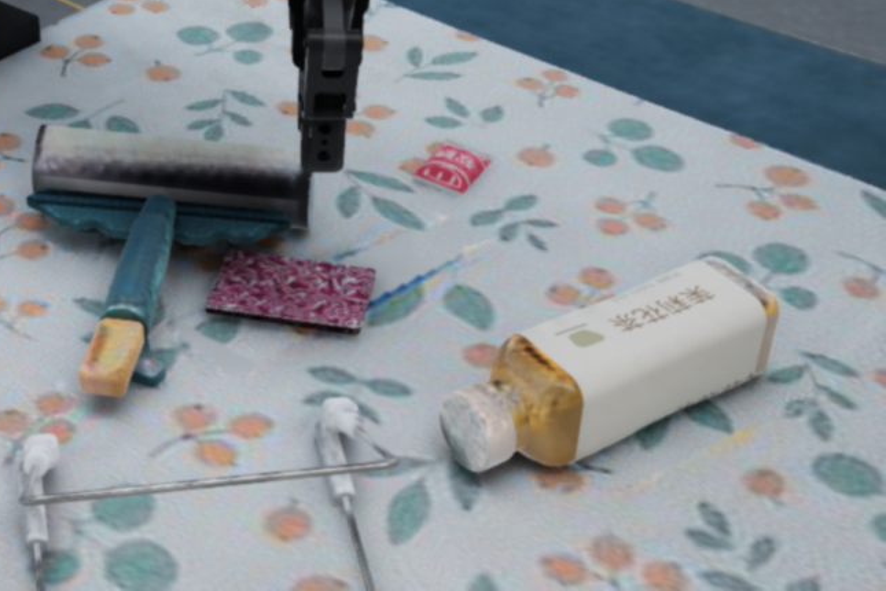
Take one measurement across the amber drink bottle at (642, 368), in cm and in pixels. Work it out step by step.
Real size ≈ 6.6 cm
Endpoints: (612, 298), (663, 417)
Apparent size = √((663 − 612)² + (417 − 298)²) = 129 px
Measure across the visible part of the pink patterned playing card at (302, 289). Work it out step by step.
Real size ≈ 8.6 cm
Endpoints: (217, 277), (368, 299)
Apparent size = √((368 − 217)² + (299 − 277)²) = 153 px
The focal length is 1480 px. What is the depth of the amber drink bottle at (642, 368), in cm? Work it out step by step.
Distance = focal length × real size / apparent size = 1480 × 6.6 / 129 = 75.7 cm
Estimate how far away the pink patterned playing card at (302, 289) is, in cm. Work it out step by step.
Distance = focal length × real size / apparent size = 1480 × 8.6 / 153 = 83.2 cm
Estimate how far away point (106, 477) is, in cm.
71.6
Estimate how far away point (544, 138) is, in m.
0.998
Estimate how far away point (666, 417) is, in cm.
76.8
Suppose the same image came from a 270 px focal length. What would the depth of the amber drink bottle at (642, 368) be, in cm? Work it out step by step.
Distance = focal length × real size / apparent size = 270 × 6.6 / 129 = 13.8 cm
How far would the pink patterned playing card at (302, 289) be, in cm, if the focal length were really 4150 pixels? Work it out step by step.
Distance = focal length × real size / apparent size = 4150 × 8.6 / 153 = 233.3 cm
